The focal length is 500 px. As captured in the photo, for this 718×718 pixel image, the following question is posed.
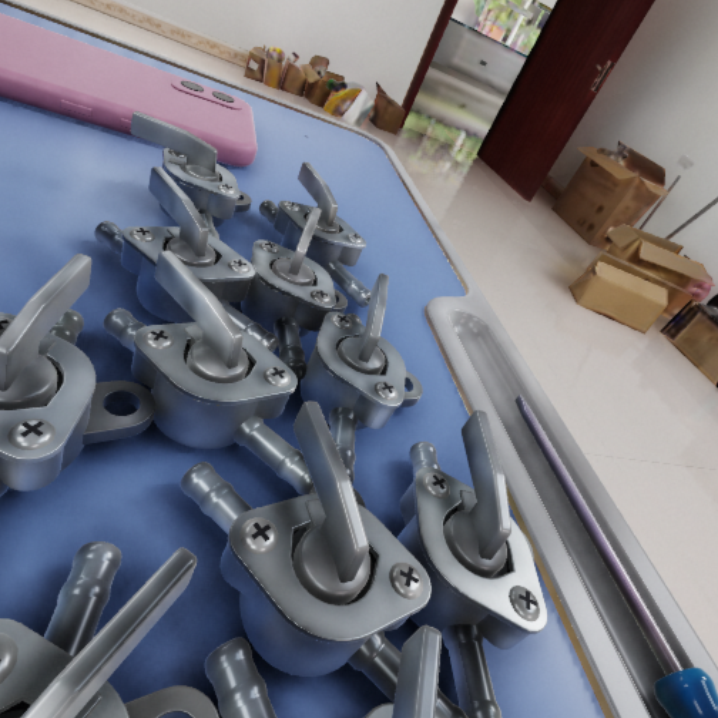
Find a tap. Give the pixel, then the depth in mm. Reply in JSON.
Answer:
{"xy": [217, 361], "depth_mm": 91}

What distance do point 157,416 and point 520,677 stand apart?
79 mm

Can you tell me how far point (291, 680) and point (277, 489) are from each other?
0.03 m

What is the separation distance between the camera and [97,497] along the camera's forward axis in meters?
0.08

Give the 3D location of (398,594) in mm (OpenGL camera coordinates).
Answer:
(6, -34, -73)

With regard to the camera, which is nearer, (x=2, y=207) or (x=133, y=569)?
(x=133, y=569)

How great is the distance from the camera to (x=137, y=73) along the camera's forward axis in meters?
0.21

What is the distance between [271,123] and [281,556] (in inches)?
9.96

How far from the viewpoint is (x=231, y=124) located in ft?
0.68

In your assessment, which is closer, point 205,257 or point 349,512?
point 349,512

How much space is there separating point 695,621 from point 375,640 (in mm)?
1490

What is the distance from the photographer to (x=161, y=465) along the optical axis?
0.09 metres

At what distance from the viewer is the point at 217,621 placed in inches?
2.98

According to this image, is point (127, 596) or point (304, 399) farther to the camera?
point (304, 399)

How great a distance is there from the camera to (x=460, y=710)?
7.2 centimetres

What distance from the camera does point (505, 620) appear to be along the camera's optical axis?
7.7 cm

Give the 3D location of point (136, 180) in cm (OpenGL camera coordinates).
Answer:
(-7.4, 6.0, -16.3)

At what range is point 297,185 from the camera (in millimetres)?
213
